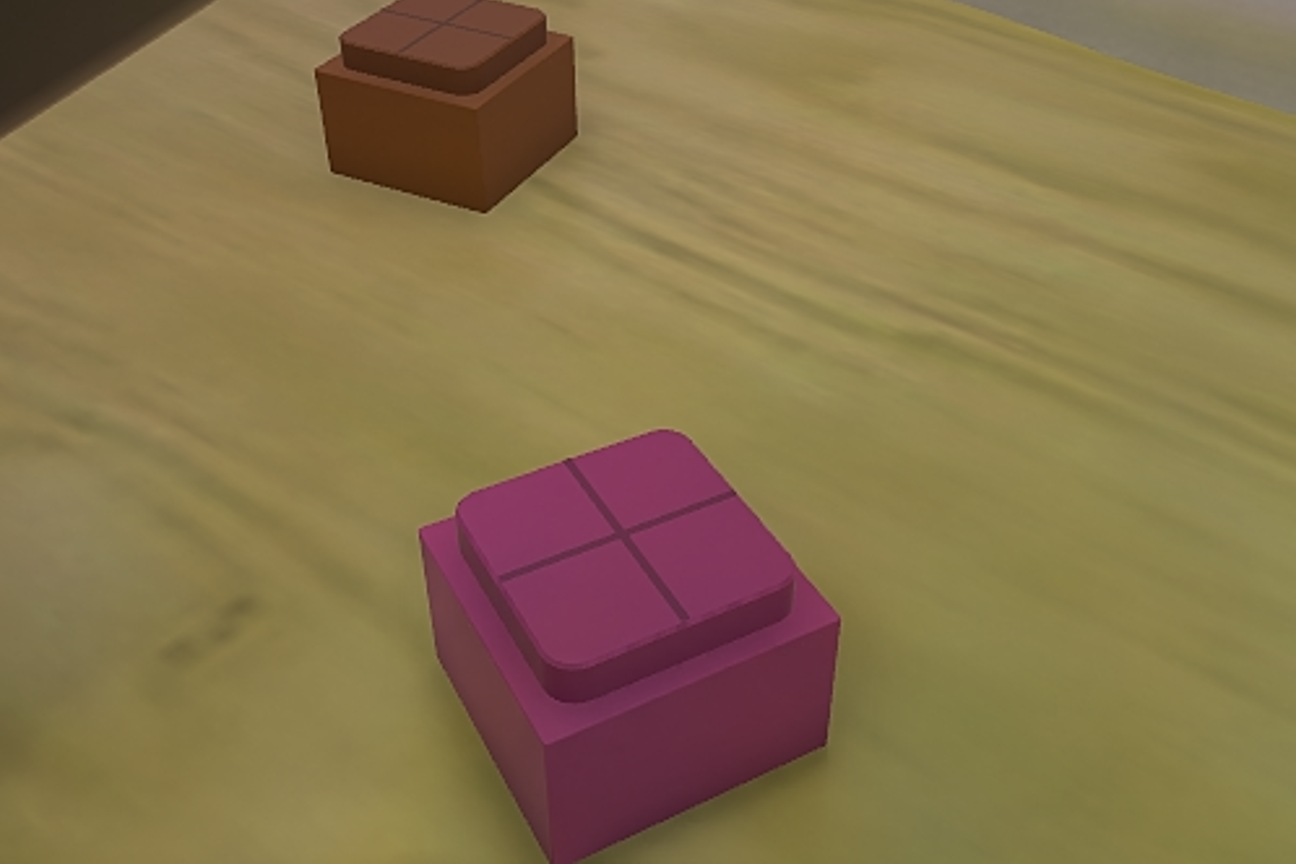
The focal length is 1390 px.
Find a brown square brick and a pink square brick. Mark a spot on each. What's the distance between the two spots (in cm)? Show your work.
Brown square brick: at (456, 76), depth ≈ 22.2 cm
Pink square brick: at (586, 620), depth ≈ 12.8 cm
Gap in the image plane ≈ 7.7 cm
Depth gap = 22.2 − 12.8 = 9.4 cm
Distance = √(gap in the image plane² + depth gap²) = √(7.7² + 9.4²) = 12.2 cm
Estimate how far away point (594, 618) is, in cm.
12.8
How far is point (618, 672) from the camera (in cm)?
12.6
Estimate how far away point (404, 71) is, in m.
0.226
